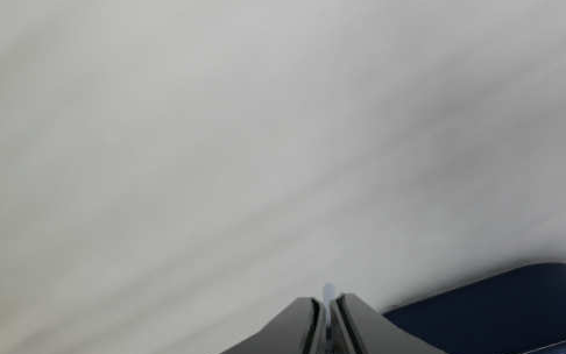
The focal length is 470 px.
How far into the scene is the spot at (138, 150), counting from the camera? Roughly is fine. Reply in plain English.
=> Relative to the camera, the spot at (138, 150) sits at a depth of 9 in.
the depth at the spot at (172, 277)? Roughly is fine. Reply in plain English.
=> The camera is separated from the spot at (172, 277) by 10 in.
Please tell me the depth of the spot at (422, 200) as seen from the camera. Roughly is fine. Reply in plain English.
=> Seen from the camera, the spot at (422, 200) lies at a depth of 9 in.
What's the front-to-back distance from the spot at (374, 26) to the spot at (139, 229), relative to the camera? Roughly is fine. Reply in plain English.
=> The additional distance from the camera to the spot at (139, 229), beyond the spot at (374, 26), is 2 in.
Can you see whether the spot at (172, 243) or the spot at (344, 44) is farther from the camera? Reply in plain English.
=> Given the spot at (172, 243) and the spot at (344, 44), the farther one from the lens is the spot at (172, 243).
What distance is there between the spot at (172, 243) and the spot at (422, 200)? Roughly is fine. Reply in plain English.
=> The direct distance between the spot at (172, 243) and the spot at (422, 200) works out to 5 in.
